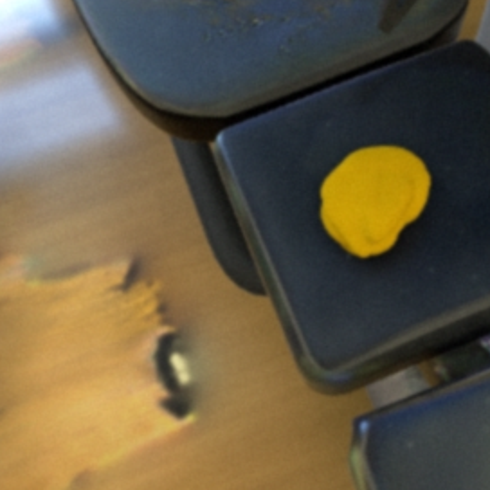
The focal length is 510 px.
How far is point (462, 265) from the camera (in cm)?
30.4
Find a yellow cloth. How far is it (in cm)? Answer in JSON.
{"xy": [357, 191], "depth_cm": 32.0}
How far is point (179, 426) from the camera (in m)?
0.708
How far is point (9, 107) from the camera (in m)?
1.095
